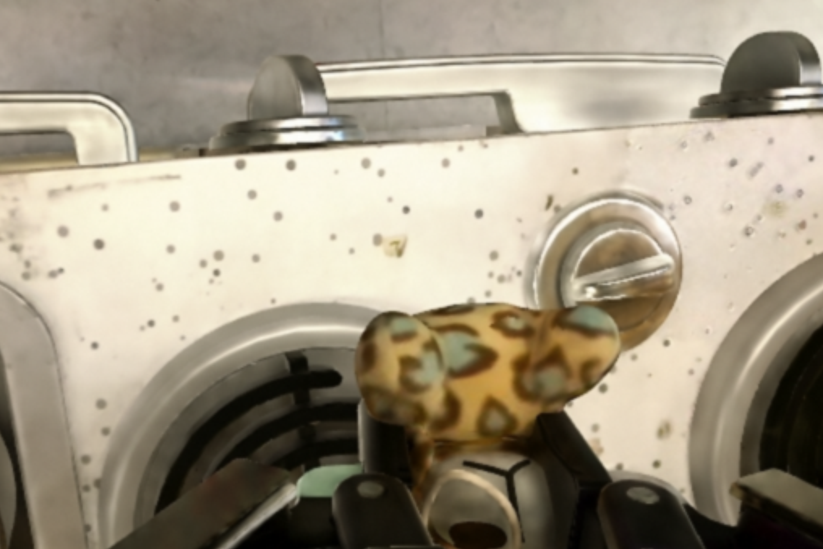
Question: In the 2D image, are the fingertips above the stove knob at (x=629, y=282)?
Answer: Nope.

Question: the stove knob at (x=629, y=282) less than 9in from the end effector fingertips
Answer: Yep.

